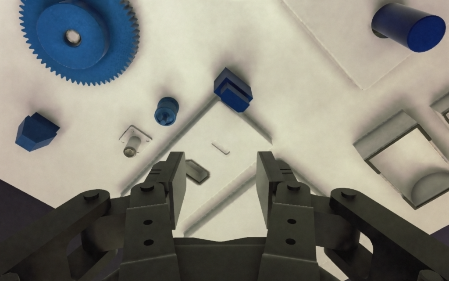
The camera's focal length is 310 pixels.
Query: Planning a pinch grasp: is the blue flanged cylinder at (161,115) narrower than the 3 cm finger gap?
Result: yes
Query: Planning a pinch grasp: is the medium blue peg at (405,22) narrower than the 0.7 cm finger gap?
Result: no
Query: Measure the blue flanged cylinder at (161,115) for me, longest side. In cm, please. No need to be exact.
Result: 2 cm
Query: Compare the depth of the medium blue peg at (405,22) and the small blue block at (39,131). Which is farther?
Result: the small blue block
Query: Can you tell how far the blue flanged cylinder at (161,115) is from the camera? In cm, please. No need to be exact.
Result: 19 cm
Query: Estimate the camera's range to the blue rectangular block at (231,91). In cm, please. No need to be exact.
Result: 17 cm
